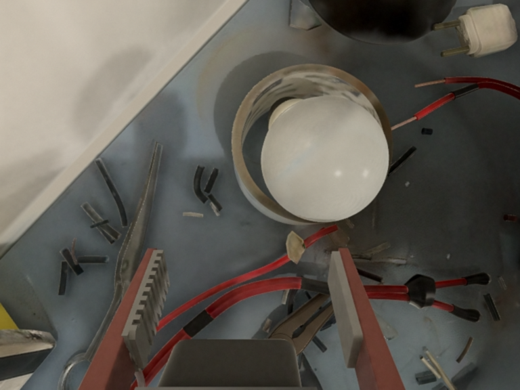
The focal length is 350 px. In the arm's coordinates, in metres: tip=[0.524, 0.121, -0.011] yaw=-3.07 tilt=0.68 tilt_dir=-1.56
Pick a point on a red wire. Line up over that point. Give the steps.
Red wire: pixel (297, 242)
Where the gripper would land: (246, 255)
Error right in the picture ~ 0.031 m
Error up in the picture ~ 0.008 m
Picture right, in the arm's axes = (cos(yaw), sin(yaw)) = (cos(-3.07), sin(-3.07)) = (-0.997, -0.072)
Picture up, in the arm's axes = (-sin(yaw), cos(yaw)) = (0.072, -0.997)
Move = error right * picture right + error up * picture up = 0.031 * (-0.997, -0.072) + 0.008 * (0.072, -0.997) = (-0.030, -0.010) m
Goal = tip + move = (0.524, 0.121) + (-0.030, -0.010) = (0.494, 0.111) m
Length of the move = sqrt((-0.030)**2 + (-0.010)**2) = 0.032 m
Lined up before moving (within 0.02 m)? 0.032 >= 0.02, so no
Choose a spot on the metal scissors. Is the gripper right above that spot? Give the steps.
Metal scissors: pixel (126, 260)
Where the gripper would land: (246, 255)
Error right in the picture ~ -0.071 m
Error up in the picture ~ -0.003 m
Picture right, in the arm's axes = (cos(yaw), sin(yaw)) = (cos(-3.07), sin(-3.07)) = (-0.997, -0.072)
Picture up, in the arm's axes = (-sin(yaw), cos(yaw)) = (0.072, -0.997)
Move = error right * picture right + error up * picture up = -0.071 * (-0.997, -0.072) + (-0.003) * (0.072, -0.997) = (0.071, 0.008) m
Goal = tip + move = (0.524, 0.121) + (0.071, 0.008) = (0.595, 0.129) m
Length of the move = sqrt(0.071**2 + 0.008**2) = 0.071 m
Lined up (within 0.02 m)? 0.071 >= 0.02, so no
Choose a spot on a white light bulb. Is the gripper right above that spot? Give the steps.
White light bulb: pixel (308, 168)
Where the gripper would land: (246, 255)
Error right in the picture ~ 0.024 m
Error up in the picture ~ 0.039 m
Picture right, in the arm's axes = (cos(yaw), sin(yaw)) = (cos(-3.07), sin(-3.07)) = (-0.997, -0.072)
Picture up, in the arm's axes = (-sin(yaw), cos(yaw)) = (0.072, -0.997)
Move = error right * picture right + error up * picture up = 0.024 * (-0.997, -0.072) + 0.039 * (0.072, -0.997) = (-0.021, -0.041) m
Goal = tip + move = (0.524, 0.121) + (-0.021, -0.041) = (0.503, 0.080) m
Length of the move = sqrt((-0.021)**2 + (-0.041)**2) = 0.046 m
Lined up (within 0.02 m)? 0.046 >= 0.02, so no
